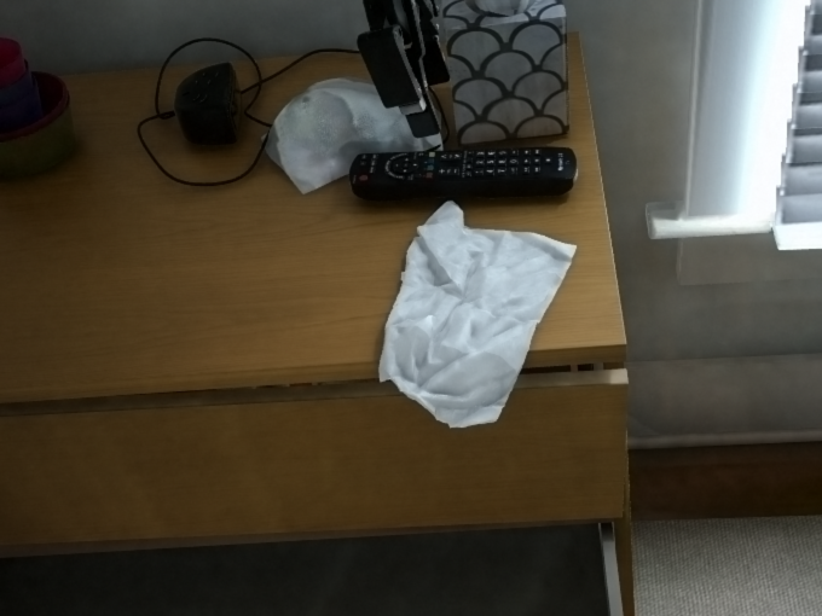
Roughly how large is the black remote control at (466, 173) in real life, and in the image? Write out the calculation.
Physical size ≈ 21.4 cm
Edge pixels: (349, 178), (577, 170)
Apparent size = √((577 − 349)² + (178 − 170)²) = 228 px
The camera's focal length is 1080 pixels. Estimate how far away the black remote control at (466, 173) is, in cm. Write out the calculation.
Distance = focal length × physical size / apparent size = 1080 × 21.4 / 228 = 101.4 cm
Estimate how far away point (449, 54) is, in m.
1.01
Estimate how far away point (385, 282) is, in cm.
95.6
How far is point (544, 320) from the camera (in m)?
0.91
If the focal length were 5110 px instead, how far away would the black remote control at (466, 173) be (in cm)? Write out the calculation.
Distance = focal length × physical size / apparent size = 5110 × 21.4 / 228 = 479.6 cm
